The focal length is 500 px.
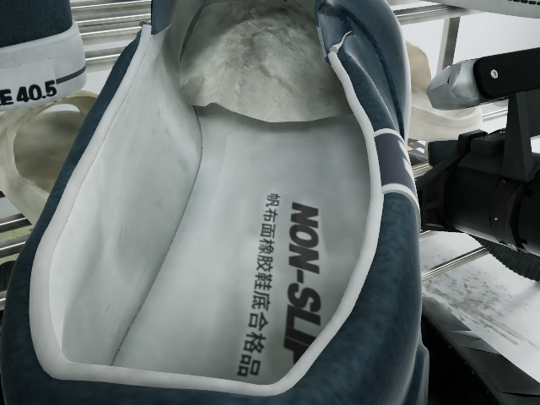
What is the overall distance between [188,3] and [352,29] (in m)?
0.088

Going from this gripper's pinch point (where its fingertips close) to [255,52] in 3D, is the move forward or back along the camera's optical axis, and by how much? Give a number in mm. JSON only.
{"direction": "forward", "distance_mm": 46}

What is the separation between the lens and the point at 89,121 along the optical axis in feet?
0.316

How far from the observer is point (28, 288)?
0.062 metres

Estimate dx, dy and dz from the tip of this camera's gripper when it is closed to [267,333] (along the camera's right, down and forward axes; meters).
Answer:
(0.004, 0.001, 0.001)

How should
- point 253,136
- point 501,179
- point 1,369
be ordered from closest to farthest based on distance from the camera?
1. point 1,369
2. point 253,136
3. point 501,179

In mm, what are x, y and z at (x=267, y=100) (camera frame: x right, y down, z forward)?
(-1, -31, 152)

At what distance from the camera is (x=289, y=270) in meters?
0.123

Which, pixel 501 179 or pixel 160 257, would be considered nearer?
pixel 160 257

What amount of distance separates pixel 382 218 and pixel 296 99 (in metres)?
0.088

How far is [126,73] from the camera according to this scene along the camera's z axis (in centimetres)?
10.9

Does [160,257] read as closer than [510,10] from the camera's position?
Yes

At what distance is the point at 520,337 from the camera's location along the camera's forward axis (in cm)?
57.0

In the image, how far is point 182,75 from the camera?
0.173 m

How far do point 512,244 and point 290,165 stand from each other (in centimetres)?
19.9

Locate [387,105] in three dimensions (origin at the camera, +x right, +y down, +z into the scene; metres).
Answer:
(0.032, -0.026, 0.134)

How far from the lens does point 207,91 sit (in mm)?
158

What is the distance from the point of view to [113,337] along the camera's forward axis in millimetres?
105

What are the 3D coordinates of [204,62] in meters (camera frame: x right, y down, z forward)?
(-0.022, -0.046, 0.164)

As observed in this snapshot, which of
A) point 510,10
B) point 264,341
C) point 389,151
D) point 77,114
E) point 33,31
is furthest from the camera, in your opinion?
point 77,114

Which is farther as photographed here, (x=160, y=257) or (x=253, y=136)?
(x=253, y=136)

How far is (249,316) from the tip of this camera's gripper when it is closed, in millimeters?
5

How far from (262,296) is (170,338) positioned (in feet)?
0.076

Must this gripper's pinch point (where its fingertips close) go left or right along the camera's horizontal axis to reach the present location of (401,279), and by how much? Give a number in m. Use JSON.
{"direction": "right", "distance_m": 0.020}

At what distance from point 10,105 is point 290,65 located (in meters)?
0.115

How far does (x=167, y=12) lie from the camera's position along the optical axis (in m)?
0.130

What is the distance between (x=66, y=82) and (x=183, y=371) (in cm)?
14.7
